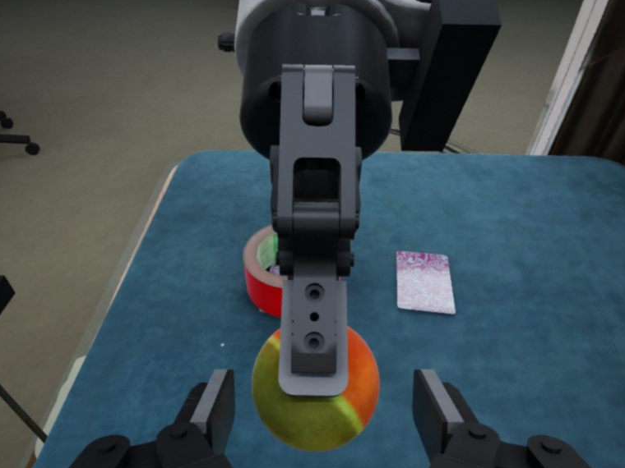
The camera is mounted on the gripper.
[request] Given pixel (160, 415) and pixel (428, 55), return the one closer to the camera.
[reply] Pixel (428, 55).
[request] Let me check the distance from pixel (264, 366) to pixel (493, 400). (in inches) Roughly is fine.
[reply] About 12 inches.
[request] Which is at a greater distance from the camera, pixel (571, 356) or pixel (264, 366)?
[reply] Pixel (571, 356).
